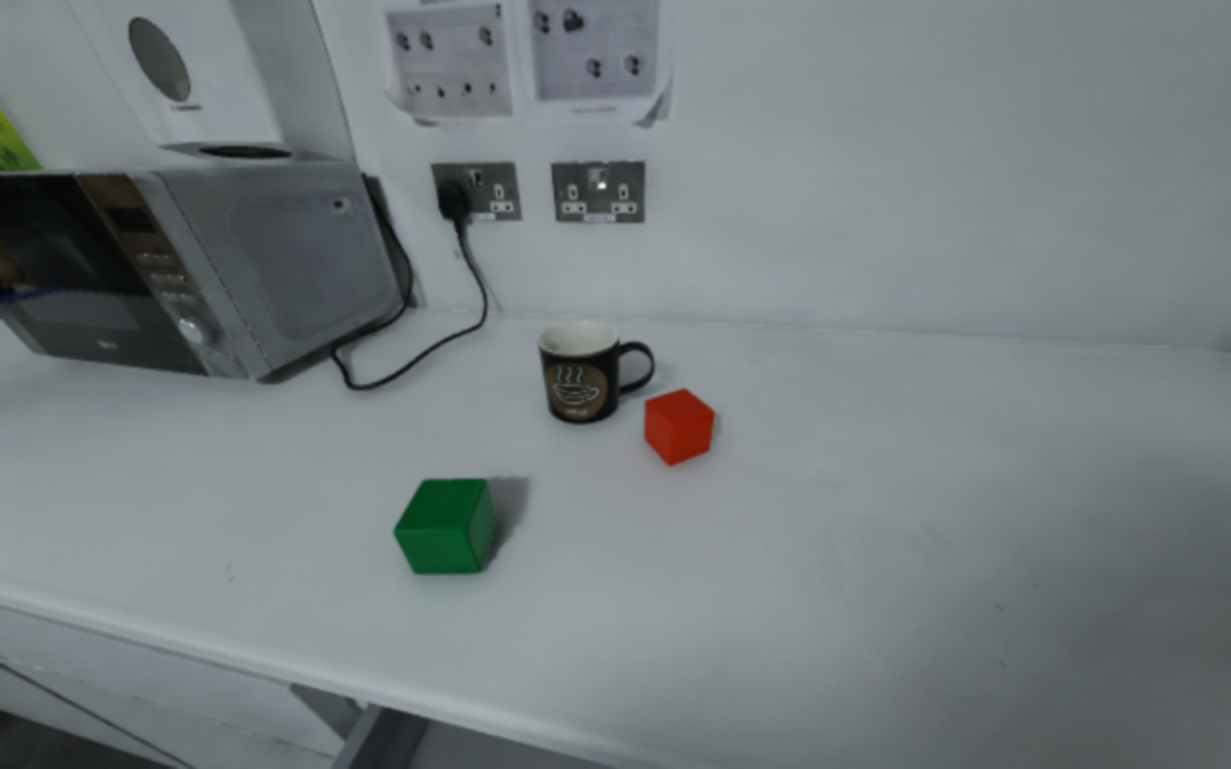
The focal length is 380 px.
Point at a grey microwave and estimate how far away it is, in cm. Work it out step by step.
Pixel: (122, 295)
Edge pixels: (198, 165), (203, 376)
Size in the image = √((203 − 198)² + (376 − 165)²) = 211 px
True size ≈ 26.2 cm
Distance from the camera = focal length × true size / size in the image = 380 × 26.2 / 211 = 47.2 cm
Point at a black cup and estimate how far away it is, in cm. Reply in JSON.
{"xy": [574, 395], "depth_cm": 41.0}
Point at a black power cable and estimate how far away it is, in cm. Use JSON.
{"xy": [452, 206], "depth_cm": 62.8}
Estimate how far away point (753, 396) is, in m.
0.472
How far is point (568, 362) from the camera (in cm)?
38.8
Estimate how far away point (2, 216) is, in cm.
44.3
